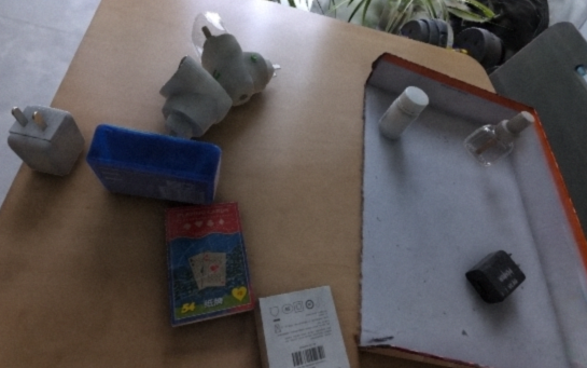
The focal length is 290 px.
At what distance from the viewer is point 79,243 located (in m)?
0.218

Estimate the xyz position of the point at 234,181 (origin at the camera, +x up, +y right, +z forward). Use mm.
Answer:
(2, -59, 282)

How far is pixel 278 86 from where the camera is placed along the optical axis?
14.31 inches

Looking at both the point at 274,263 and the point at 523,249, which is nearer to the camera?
the point at 274,263

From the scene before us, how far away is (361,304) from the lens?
254mm

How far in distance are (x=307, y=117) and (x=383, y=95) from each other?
0.131 metres

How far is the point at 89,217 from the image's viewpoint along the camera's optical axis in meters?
0.229

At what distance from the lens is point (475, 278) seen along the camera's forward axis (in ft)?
0.950

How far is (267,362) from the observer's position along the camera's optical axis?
0.637 feet

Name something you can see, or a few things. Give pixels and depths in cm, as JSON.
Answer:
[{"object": "white charger plug", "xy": [44, 148], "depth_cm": 20.7}, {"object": "blue plastic box", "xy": [179, 166], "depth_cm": 21.0}, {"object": "white plug-in vaporizer", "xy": [195, 100], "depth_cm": 26.2}, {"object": "clear refill bottle", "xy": [488, 141], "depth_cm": 36.7}, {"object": "white carton box", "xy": [306, 348], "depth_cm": 20.3}]

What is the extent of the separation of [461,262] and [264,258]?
0.694ft

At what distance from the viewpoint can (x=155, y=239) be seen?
23.5 cm

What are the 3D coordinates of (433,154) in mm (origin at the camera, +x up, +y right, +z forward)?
(37, 180, 378)

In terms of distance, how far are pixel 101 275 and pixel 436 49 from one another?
58.3cm

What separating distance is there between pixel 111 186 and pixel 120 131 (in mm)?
52

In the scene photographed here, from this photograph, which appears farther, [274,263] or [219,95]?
[219,95]

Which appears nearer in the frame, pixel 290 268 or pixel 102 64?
pixel 290 268

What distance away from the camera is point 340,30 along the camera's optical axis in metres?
0.463
